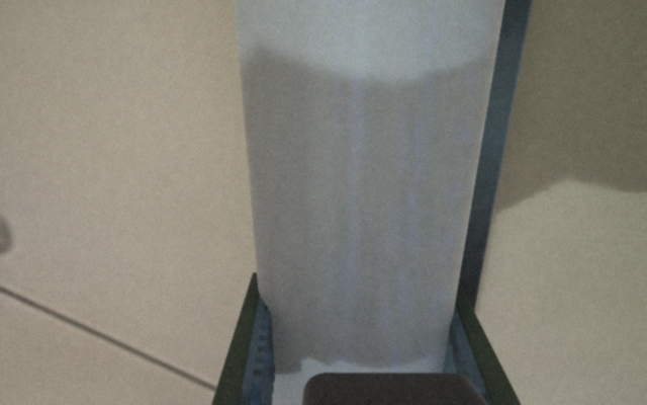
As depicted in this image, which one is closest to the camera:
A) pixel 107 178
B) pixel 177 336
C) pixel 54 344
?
pixel 107 178

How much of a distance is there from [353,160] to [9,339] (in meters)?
0.31

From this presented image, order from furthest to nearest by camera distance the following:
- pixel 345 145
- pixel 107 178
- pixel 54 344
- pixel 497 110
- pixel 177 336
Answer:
1. pixel 54 344
2. pixel 177 336
3. pixel 107 178
4. pixel 497 110
5. pixel 345 145

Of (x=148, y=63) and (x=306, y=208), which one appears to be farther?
(x=148, y=63)

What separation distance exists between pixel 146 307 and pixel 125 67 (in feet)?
0.42

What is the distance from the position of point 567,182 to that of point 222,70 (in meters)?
0.13

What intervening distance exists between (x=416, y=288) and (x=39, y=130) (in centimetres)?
19.7

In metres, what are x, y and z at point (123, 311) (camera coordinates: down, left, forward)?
(0.059, 0.108, 0.280)

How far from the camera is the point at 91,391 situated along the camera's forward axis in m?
0.33

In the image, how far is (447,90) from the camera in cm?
9.7

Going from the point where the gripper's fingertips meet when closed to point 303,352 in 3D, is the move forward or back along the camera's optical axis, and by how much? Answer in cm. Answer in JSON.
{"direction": "back", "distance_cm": 2.4}

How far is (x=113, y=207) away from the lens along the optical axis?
9.65 inches

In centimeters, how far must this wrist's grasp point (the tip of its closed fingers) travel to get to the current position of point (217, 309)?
11.7

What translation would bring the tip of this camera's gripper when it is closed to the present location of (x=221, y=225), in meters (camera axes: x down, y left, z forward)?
(-0.022, 0.055, 0.071)

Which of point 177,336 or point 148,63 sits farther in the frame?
point 177,336

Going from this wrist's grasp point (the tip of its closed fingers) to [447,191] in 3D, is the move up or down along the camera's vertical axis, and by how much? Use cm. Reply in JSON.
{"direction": "up", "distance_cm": 3.5}

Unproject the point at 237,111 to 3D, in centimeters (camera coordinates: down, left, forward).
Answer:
(-3.5, 3.4, 20.3)

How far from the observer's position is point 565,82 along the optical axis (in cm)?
16.5

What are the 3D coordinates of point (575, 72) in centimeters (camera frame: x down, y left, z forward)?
(-4.1, -7.9, 16.3)

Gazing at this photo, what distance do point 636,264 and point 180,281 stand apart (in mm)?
198

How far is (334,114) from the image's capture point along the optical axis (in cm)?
10.0

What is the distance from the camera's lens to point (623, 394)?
0.21 metres

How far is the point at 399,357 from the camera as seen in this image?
130 mm

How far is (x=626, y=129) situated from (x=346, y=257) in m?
0.11

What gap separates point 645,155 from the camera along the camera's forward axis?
16.9cm

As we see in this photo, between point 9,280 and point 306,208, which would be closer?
point 306,208

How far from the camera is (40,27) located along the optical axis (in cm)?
20.9
